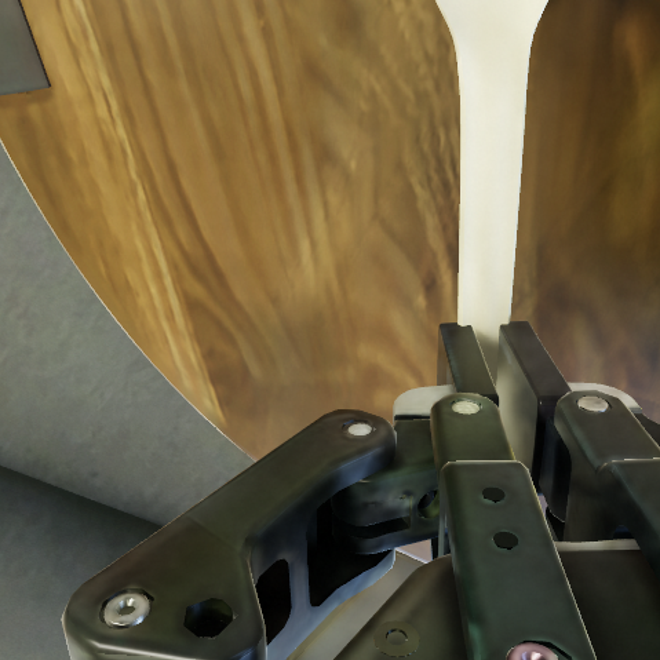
### Camera distance of the surface at (451, 183)?
(1) 114.4 centimetres
(2) 26.6 centimetres
(3) 55.2 centimetres
(4) 12.8 centimetres
2

### What depth would a depth sensor at the camera report for the surface at (427, 31)?
(1) 23.7 centimetres
(2) 10.8 centimetres
(3) 4.9 centimetres
(4) 2.3 centimetres
1

### depth of the surface at (50, 436)
(1) 120.2 centimetres
(2) 405.2 centimetres
(3) 65.5 centimetres
(4) 220.7 centimetres
1

### Which object has the greater depth, the surface at (145, 221) or the surface at (46, 546)?
(1) the surface at (145, 221)
(2) the surface at (46, 546)
2

### How much distance separates the camera from the surface at (330, 248)?
(1) 28.0 centimetres
(2) 47.9 centimetres
(3) 139.6 centimetres
(4) 81.7 centimetres
1

### Estimate the distance between the camera and the surface at (387, 313).
(1) 19.0 centimetres
(2) 7.7 centimetres
(3) 12.1 centimetres
(4) 29.7 centimetres
4

### Any idea how far the surface at (451, 183) is from the surface at (46, 546)?
(1) 65.1 centimetres
(2) 111.9 centimetres
2

